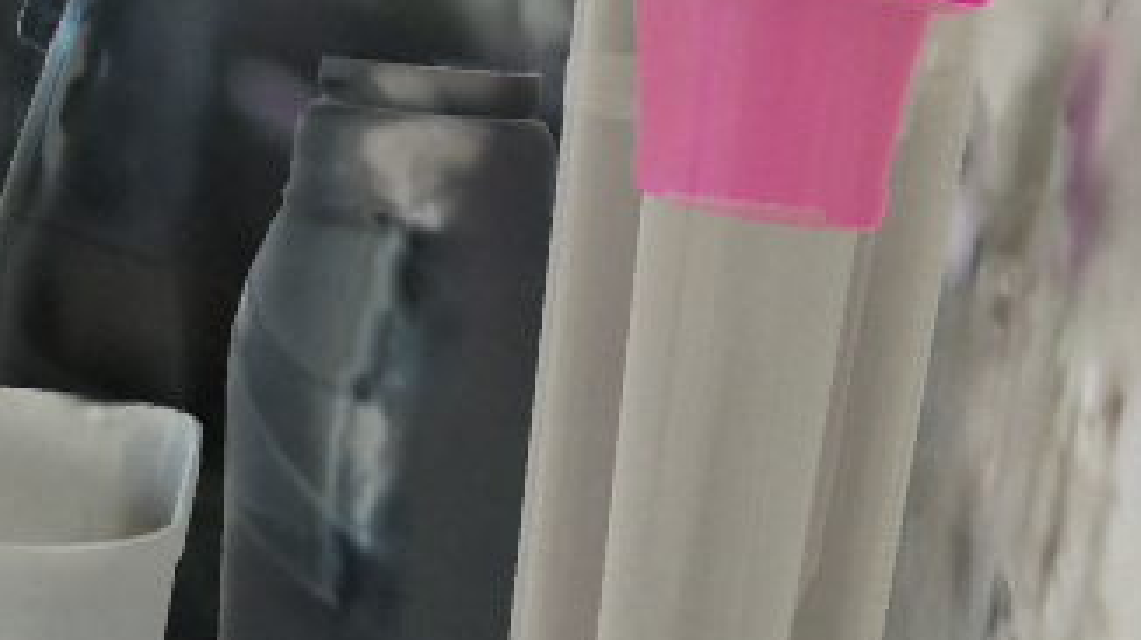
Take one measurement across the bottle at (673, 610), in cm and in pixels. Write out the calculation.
Actual span: about 7.5 cm
Endpoints: (514, 594), (881, 633)
Span in the image = sqrt((881 - 514)^2 + (633 - 594)^2) = 369 px
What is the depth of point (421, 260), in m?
0.424
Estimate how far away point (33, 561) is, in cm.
39.1
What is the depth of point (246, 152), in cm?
55.8
